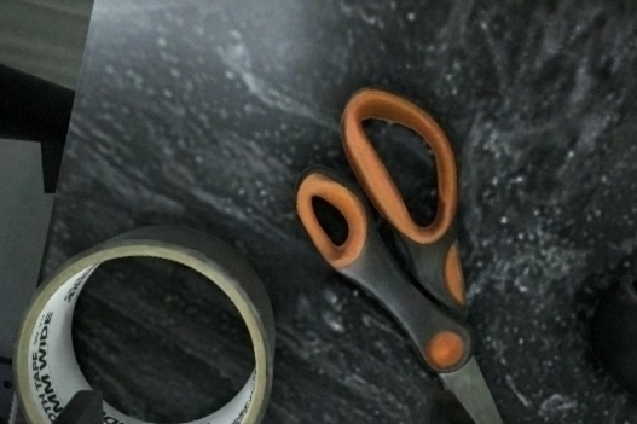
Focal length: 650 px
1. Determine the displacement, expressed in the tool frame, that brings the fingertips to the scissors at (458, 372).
Right by 75 millimeters, down by 13 millimeters and forward by 76 millimeters.
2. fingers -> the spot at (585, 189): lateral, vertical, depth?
Right by 125 millimeters, up by 59 millimeters and forward by 83 millimeters.
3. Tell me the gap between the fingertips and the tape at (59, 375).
100 millimeters.
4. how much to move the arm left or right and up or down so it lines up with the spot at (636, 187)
Right by 145 millimeters and up by 59 millimeters.
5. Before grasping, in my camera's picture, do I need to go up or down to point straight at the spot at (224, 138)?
Up.
